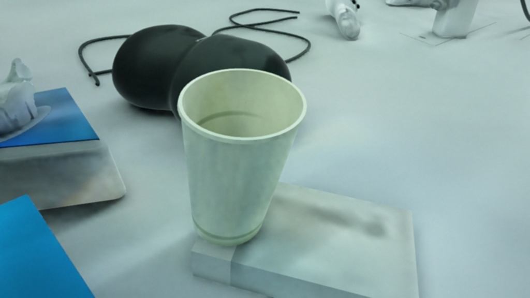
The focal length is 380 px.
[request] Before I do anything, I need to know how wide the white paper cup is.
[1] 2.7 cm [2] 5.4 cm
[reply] 2
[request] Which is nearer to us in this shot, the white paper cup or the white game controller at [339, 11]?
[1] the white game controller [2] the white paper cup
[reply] 2
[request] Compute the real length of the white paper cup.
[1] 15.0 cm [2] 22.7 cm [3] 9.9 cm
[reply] 3
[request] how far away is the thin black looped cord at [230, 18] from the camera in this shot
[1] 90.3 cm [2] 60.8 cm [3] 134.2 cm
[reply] 2
